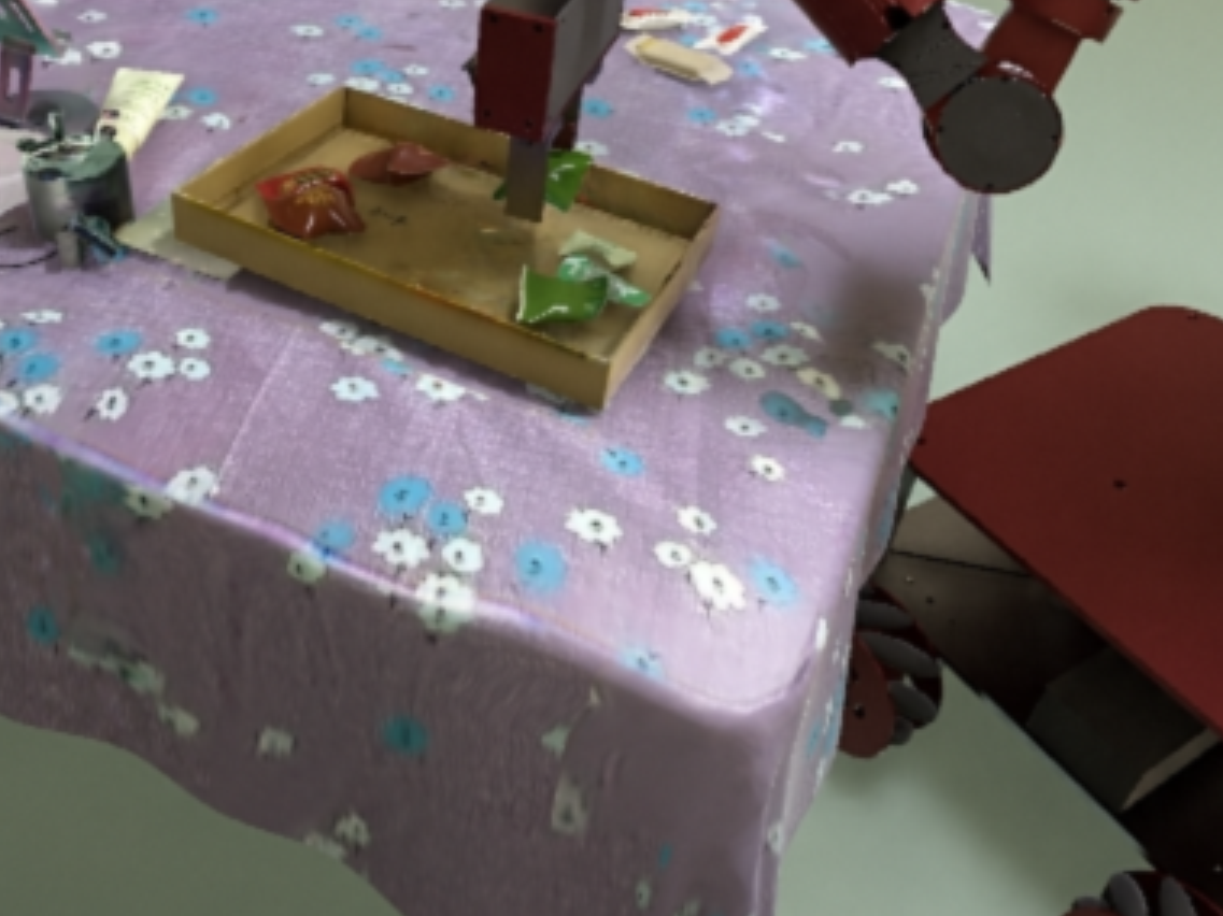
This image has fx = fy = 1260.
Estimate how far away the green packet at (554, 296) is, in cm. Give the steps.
Real size ≈ 5.4 cm
Edges: (519, 294), (606, 301)
Size in pixels = √((606 - 519)² + (301 - 294)²) = 87 px
Distance from the camera = focal length × real size / size in pixels = 1260 × 5.4 / 87 = 78.2 cm
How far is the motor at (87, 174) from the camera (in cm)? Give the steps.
Real size ≈ 6.3 cm
Edges: (26, 183), (128, 169)
Size in pixels = √((128 - 26)² + (183 - 169)²) = 103 px
Distance from the camera = focal length × real size / size in pixels = 1260 × 6.3 / 103 = 77.1 cm
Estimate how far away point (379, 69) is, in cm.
106.8
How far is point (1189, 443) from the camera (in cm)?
133.8
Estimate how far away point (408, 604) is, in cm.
61.7
